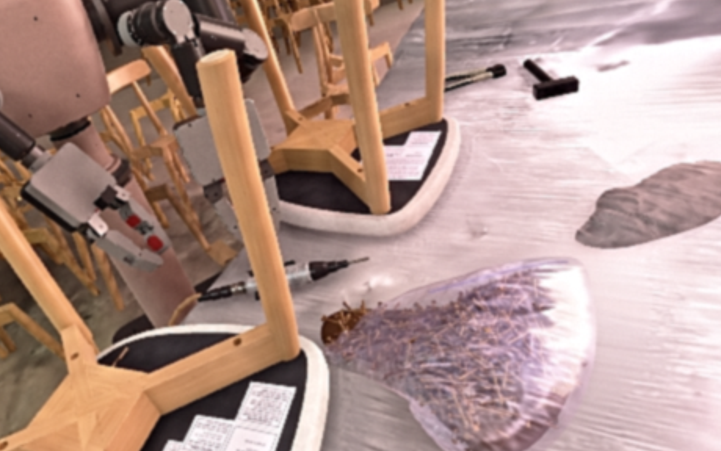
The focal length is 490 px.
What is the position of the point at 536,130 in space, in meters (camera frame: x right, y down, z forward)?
(0.382, -0.211, 1.166)

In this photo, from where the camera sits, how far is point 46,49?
2.883 ft

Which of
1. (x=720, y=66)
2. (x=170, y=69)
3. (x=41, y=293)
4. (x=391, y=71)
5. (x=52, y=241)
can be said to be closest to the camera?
(x=41, y=293)

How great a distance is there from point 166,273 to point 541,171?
0.941m

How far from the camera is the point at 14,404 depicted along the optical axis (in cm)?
170.4

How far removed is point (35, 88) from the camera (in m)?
0.893

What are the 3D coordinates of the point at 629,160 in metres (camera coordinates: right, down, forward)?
(0.498, -0.122, 1.016)

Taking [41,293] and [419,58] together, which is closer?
[41,293]

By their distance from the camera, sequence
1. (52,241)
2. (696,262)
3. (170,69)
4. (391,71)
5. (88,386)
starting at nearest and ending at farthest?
(88,386) < (696,262) < (170,69) < (391,71) < (52,241)

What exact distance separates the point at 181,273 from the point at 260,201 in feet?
2.931

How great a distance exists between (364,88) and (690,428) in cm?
58.5

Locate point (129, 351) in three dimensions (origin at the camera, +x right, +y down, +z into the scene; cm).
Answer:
(-37.9, 20.6, 73.9)

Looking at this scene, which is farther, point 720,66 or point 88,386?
point 720,66

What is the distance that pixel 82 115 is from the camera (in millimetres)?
966

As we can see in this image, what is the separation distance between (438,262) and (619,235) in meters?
0.277

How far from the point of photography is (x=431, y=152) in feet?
3.520

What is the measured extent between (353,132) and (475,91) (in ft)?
1.447

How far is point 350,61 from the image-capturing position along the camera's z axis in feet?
2.385

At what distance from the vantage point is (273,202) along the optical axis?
0.911 m

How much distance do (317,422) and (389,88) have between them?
114.8 centimetres

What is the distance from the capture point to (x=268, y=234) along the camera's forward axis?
0.561 meters

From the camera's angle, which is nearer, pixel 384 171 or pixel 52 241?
pixel 384 171

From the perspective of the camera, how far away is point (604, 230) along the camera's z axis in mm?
846
